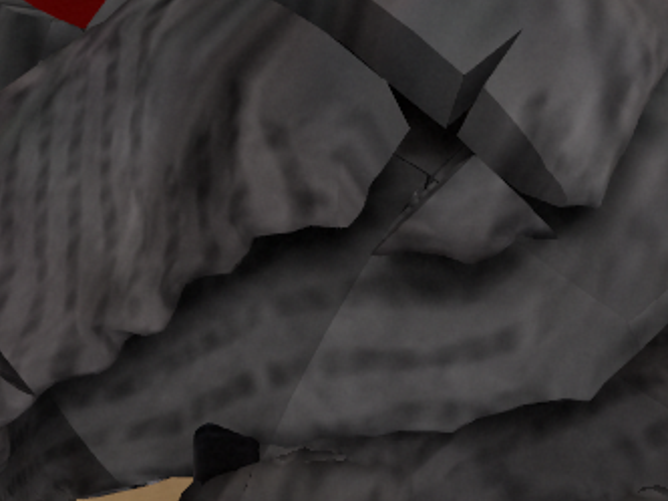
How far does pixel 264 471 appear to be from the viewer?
0.464 feet

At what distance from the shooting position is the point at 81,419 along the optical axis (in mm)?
164

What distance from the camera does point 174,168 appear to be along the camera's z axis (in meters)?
0.162

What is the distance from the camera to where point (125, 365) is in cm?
16.7

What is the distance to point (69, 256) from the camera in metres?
0.166

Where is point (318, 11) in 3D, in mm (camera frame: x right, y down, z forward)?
(-2, -28, 169)

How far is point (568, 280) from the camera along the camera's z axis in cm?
16.1

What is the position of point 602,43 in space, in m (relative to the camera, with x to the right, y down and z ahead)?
(0.030, -0.024, 0.167)

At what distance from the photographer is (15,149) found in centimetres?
17.7

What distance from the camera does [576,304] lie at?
0.160 meters

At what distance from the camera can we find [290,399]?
0.153 meters

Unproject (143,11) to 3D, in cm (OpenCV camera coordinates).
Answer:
(-2.3, -2.9, 17.4)

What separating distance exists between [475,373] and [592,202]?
0.90 inches
